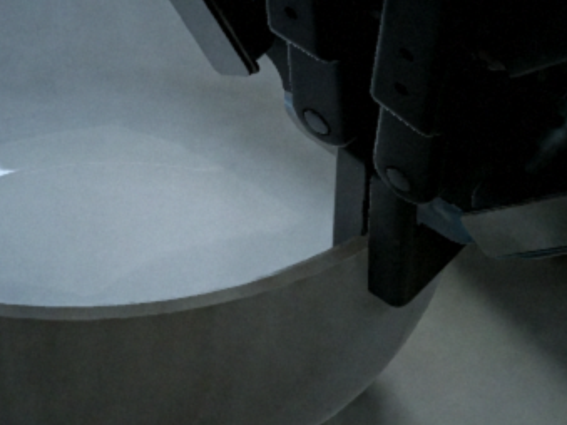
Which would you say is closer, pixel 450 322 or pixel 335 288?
pixel 335 288

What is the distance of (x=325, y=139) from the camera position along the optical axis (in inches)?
22.16

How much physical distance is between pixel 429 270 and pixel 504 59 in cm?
8.2

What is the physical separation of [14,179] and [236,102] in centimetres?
4.5

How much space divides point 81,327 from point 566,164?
0.08 meters

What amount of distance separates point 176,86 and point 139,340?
0.423ft

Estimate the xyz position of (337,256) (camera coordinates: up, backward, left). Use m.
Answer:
(-0.007, -0.580, -0.008)

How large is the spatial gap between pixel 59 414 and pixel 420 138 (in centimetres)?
8.5

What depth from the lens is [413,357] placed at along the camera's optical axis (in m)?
0.68

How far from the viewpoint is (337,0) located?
53.1cm

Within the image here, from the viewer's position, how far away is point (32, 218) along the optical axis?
26.68 inches

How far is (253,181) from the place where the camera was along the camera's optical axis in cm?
68.3

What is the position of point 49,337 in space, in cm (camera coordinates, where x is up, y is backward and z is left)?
(-1.9, -57.3, 3.7)

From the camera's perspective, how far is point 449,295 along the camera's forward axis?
27.41 inches

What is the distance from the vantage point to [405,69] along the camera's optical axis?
1.717 feet

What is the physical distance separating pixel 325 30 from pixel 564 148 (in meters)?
0.04

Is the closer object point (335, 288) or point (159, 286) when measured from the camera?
point (335, 288)

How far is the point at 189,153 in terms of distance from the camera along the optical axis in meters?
0.69

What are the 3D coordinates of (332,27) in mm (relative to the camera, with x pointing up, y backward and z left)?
(27, -534, -7)

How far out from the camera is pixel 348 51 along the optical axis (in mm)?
543
